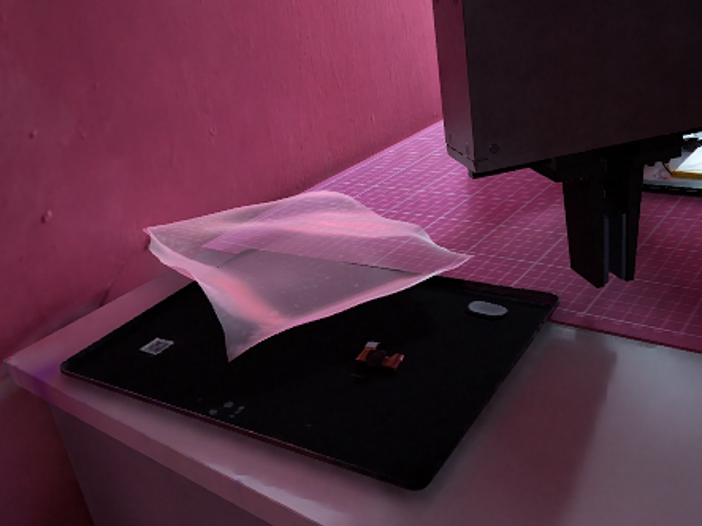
Q: what is distance of the point at 572,387 to the camera
A: It's 33.8 cm away.
Q: The translucent plastic bag @ 338,270 or the point at 347,156: which one is nearer the camera?
A: I'd say the translucent plastic bag @ 338,270.
Q: What's the z-distance of the point at 32,320 from the camera?
A: Somewhere near 47.0 cm.
Q: In this picture, how far from the camera is the point at 202,387?
A: Somewhere near 37.5 cm.
Q: Estimate depth: the point at 324,111.
A: The camera is 68.4 cm from the point at 324,111.
Q: Depth of the point at 476,86 from the viewer?
A: Close to 32.0 cm.
Q: I want to know how far the point at 78,504 is from the camera.
A: 51.9 cm or so.
